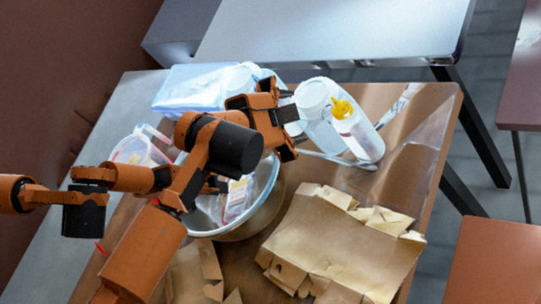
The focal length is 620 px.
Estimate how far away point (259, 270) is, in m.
1.109
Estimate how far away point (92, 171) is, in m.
0.835
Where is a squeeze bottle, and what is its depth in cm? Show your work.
Location: (361, 130)
Endpoints: (347, 144), (372, 125)
Size in the image = sqrt((372 - 347)^2 + (144 - 125)^2) = 31 px
True size: about 5.4 cm
Distance from the camera = focal length * true size / size in the image = 620 * 5.4 / 31 = 108.0 cm
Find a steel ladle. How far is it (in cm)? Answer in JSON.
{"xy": [367, 167], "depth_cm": 109.1}
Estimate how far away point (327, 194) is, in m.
1.109
